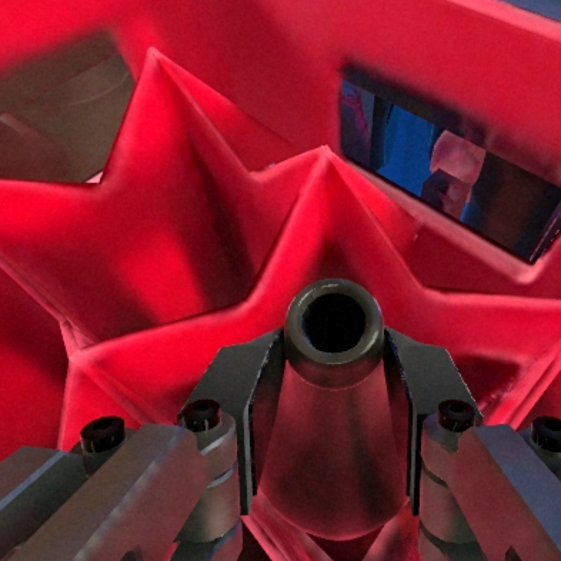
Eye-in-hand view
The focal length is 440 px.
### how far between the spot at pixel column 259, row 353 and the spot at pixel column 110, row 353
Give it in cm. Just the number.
5.2

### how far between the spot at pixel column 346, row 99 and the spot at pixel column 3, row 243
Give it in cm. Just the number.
24.1

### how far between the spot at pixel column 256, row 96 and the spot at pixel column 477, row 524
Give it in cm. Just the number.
32.8

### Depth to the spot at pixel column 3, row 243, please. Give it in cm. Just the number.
19.9

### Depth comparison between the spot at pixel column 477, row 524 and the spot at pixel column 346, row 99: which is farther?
spot at pixel column 346, row 99

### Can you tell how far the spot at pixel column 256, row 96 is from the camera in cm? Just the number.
32.9

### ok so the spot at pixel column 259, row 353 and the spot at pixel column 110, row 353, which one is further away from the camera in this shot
spot at pixel column 110, row 353

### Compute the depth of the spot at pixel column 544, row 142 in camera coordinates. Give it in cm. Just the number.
18.2

